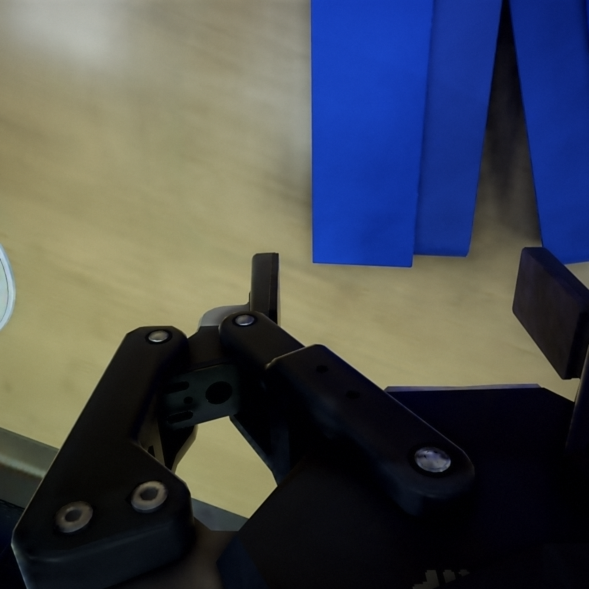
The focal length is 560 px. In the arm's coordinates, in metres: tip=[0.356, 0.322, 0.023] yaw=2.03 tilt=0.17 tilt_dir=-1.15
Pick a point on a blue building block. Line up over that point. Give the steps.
Blue building block: at (378, 56)
Going straight down, the gripper lands at: (394, 233)
Offset right in the picture ≈ -0.009 m
Offset up in the picture ≈ 0.061 m
Picture right, in the arm's axes = (cos(yaw), sin(yaw)) = (cos(2.03), sin(2.03)) = (-0.443, 0.896)
Picture up, in the arm's axes = (-sin(yaw), cos(yaw)) = (-0.896, -0.443)
Move = offset right · picture right + offset up · picture up = -0.009 · (-0.443, 0.896) + 0.061 · (-0.896, -0.443) = (-0.051, -0.035) m
New position = tip + move = (0.356, 0.322) + (-0.051, -0.035) = (0.305, 0.287) m
Length of the move = √((-0.051)² + (-0.035)²) = 0.062 m
Already lined up (within 0.02 m)? 0.062 ≥ 0.02, so no
